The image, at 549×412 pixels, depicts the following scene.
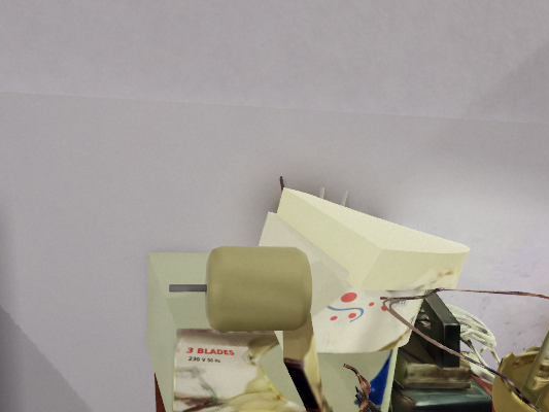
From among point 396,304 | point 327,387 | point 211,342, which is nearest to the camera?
point 396,304

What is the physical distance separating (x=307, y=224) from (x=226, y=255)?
212mm

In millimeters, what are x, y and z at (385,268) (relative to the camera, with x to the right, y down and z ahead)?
(130, 73, 686)

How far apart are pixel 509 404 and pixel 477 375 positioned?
1.123ft

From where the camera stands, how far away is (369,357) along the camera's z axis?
881 mm

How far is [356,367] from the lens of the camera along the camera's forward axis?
2.900 feet

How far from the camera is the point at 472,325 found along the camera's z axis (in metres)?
1.011

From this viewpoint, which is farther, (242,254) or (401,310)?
(401,310)

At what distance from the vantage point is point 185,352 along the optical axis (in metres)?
0.832

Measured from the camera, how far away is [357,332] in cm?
74.3

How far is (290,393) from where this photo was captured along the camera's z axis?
34.75 inches

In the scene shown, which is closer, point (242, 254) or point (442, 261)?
point (242, 254)

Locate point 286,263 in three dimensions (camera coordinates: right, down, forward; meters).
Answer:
(0.013, 0.061, 0.626)

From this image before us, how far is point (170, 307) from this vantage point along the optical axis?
2.855ft

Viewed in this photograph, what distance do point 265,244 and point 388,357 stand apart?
9.96 inches

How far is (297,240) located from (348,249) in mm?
93

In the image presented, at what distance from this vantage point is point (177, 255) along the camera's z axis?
3.431ft

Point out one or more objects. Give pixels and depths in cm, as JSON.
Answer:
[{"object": "cream fan without guard", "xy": [266, 295], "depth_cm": 61.0}]
